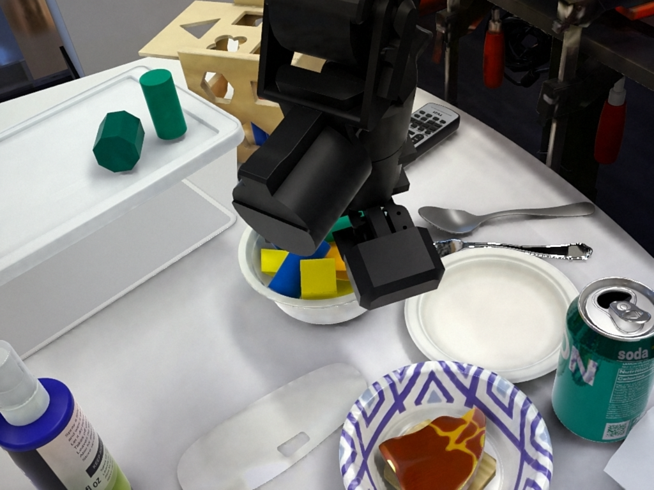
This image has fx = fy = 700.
(1) distance camera the spot at pixel [594, 134]
Tell me briefly.
Solution: 848 millimeters, roughly.
(2) Find which of the whitish oval slab at [244, 458] and the green cylinder at [168, 106] lies farther from the camera. Tell me briefly.
Solution: Looks like the green cylinder.
(3) From where the camera is, is the spot at pixel [191, 18] the more distant one compared to the silver spoon at [465, 219]?
Solution: yes
(4) The spot at pixel [562, 2] vs the toy steak at [411, 455], which is nearer the lens? Tell me briefly.
Solution: The toy steak at [411, 455], I think.
(5) The spot at pixel [638, 322] is how far from the camera? Tell me briefly.
Solution: Close to 442 millimeters.
(6) Check: the spot at pixel [441, 178] nearer than 400 millimeters to camera?
Solution: no
(7) Camera-to-spot at pixel [292, 51] range? Answer in a sentence.
Solution: The spot at pixel [292, 51] sits about 406 millimeters away.
(8) How far is the silver spoon at [465, 219] located from the spot at pixel [191, 18]? Tell me briefly.
Solution: Just about 400 millimeters.
